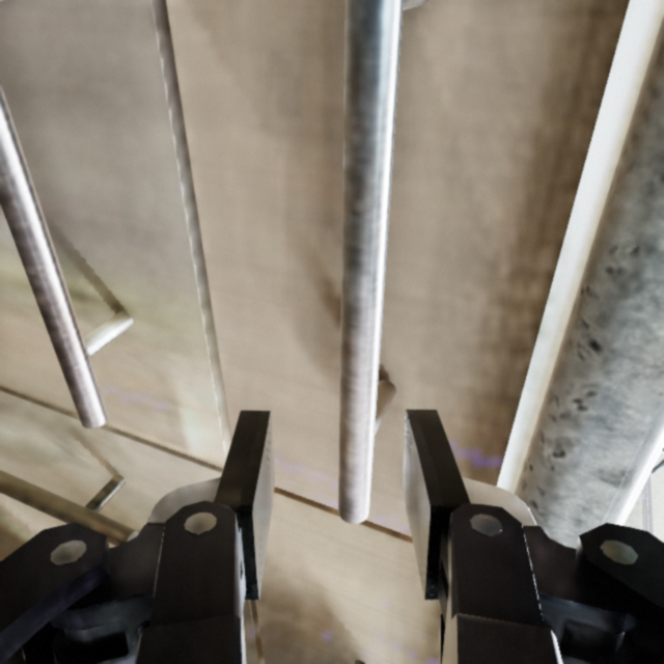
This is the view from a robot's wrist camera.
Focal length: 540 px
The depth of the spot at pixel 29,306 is 11.0 in.
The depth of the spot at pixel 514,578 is 3.0 in.
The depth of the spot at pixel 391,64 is 4.5 in.
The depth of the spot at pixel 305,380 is 8.9 in.
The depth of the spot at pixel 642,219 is 4.2 in.
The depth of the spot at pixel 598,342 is 4.9 in.
